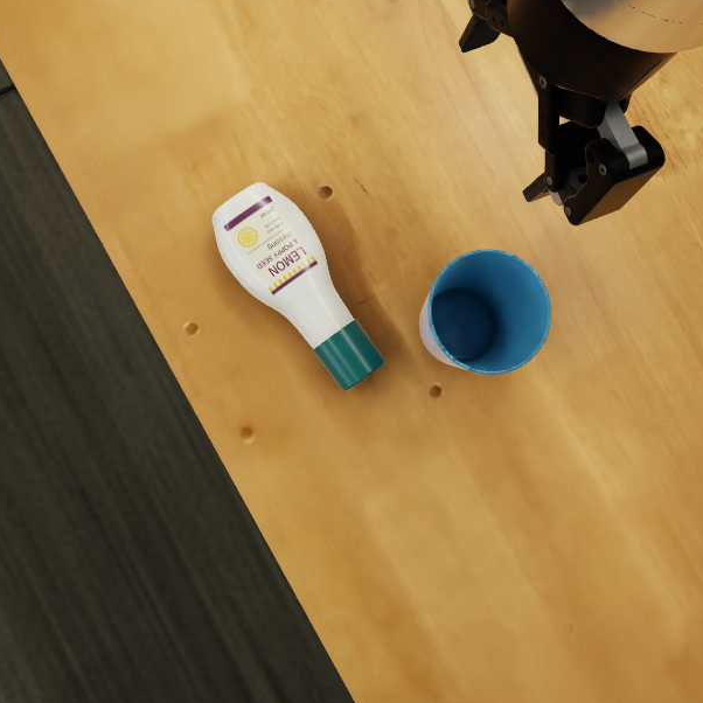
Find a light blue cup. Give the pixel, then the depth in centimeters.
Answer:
[468, 322], 59.3 centimeters

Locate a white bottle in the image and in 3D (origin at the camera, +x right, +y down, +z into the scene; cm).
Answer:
[277, 239], at (-4.8, -7.3, 55.0)

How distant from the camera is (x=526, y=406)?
23.47 inches

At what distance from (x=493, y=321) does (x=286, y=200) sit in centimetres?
16.7

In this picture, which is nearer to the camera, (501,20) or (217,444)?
(501,20)

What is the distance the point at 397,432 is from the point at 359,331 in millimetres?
80

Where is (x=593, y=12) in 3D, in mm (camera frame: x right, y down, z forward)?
(84, -117, 291)

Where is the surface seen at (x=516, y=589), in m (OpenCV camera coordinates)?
(0.114, 0.164, 0.586)

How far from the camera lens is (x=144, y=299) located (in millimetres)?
572

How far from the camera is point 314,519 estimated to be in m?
0.574

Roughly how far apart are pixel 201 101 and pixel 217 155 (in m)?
0.041

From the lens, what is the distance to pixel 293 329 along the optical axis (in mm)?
582

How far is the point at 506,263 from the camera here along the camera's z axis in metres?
0.528

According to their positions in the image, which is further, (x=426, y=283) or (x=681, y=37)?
(x=426, y=283)

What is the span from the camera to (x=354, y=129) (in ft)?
1.960

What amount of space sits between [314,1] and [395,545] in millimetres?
388

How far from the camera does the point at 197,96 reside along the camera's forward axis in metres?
0.587

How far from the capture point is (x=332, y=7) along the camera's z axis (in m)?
0.602

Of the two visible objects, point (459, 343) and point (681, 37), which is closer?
point (681, 37)
